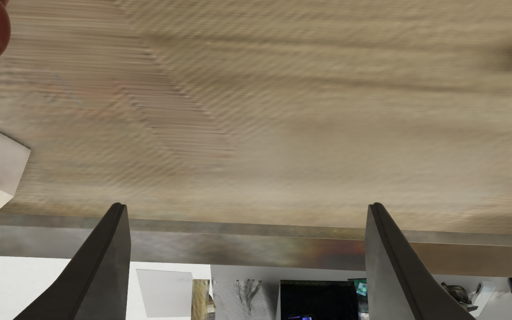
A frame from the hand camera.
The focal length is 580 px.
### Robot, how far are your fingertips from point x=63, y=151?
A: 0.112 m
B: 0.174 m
B

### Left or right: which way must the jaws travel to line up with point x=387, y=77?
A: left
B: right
B

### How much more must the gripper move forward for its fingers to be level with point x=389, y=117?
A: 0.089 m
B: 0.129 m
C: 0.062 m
B

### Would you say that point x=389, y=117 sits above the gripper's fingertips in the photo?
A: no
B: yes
B

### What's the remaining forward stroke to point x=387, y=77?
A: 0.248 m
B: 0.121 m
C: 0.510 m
B

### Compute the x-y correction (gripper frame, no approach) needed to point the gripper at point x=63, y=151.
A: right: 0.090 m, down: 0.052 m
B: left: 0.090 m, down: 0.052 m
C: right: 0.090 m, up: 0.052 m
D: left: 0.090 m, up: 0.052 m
B

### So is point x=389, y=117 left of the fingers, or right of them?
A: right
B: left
A

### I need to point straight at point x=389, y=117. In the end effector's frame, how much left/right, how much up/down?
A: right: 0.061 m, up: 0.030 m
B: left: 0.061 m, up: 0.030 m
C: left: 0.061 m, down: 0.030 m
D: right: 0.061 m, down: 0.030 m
D

